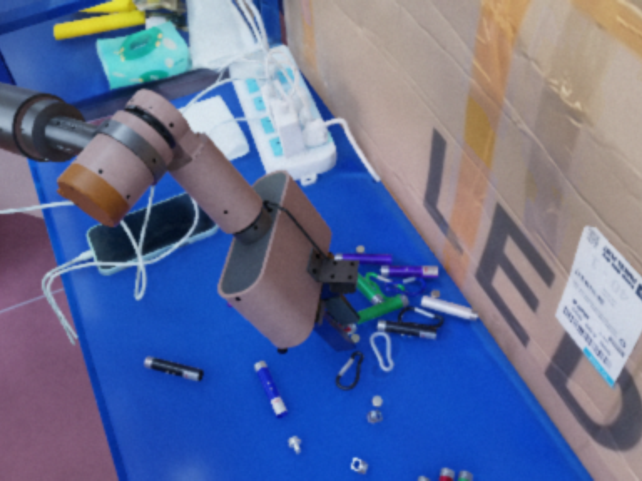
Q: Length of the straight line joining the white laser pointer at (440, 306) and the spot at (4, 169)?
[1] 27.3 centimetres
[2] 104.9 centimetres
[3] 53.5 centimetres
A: 2
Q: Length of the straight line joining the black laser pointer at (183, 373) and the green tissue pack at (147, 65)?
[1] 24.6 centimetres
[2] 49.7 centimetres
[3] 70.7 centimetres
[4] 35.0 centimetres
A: 2
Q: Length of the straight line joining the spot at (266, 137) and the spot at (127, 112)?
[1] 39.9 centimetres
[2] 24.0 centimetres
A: 1
